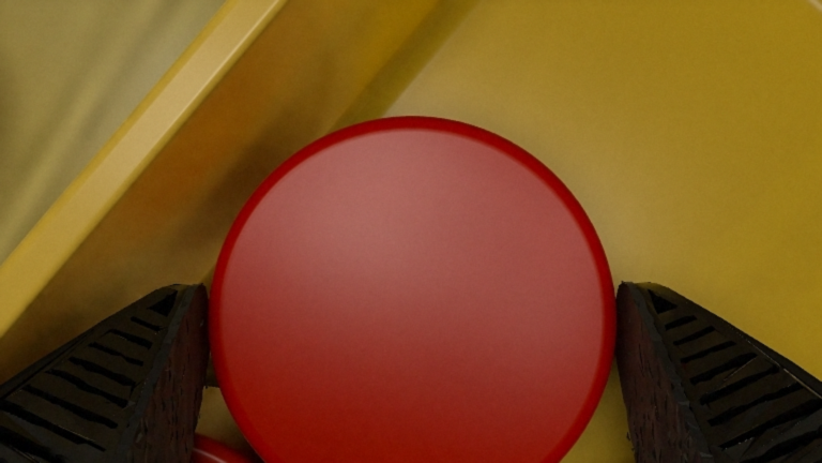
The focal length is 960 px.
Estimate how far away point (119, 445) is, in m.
0.097
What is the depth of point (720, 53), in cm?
16.2
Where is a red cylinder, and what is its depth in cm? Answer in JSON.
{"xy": [331, 322], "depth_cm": 12.5}
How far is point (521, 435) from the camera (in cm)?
12.5
